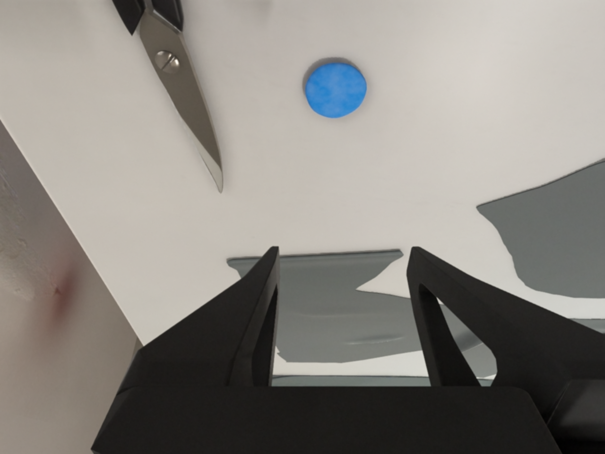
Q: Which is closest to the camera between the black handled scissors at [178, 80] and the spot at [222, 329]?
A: The spot at [222, 329].
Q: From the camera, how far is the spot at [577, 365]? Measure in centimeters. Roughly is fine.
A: 6 centimeters.
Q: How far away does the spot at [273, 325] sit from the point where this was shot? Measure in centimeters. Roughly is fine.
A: 12 centimeters.
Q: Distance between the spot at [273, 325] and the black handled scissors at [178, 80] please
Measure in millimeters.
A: 133 millimeters.
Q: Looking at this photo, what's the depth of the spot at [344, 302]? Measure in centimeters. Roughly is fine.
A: 44 centimeters.
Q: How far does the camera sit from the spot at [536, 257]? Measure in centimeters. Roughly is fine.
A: 35 centimeters.
